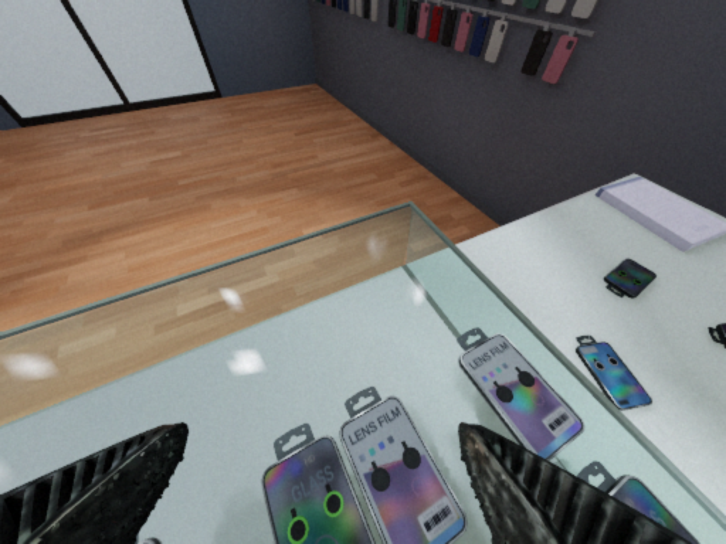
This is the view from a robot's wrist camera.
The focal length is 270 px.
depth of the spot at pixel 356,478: 186 mm
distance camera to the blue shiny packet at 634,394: 370 mm
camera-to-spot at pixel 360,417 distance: 209 mm
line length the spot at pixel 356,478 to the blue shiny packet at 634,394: 425 mm
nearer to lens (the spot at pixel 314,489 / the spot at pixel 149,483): the spot at pixel 149,483
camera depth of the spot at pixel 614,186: 659 mm
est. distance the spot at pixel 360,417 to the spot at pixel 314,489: 54 mm
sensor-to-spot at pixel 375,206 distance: 1876 mm
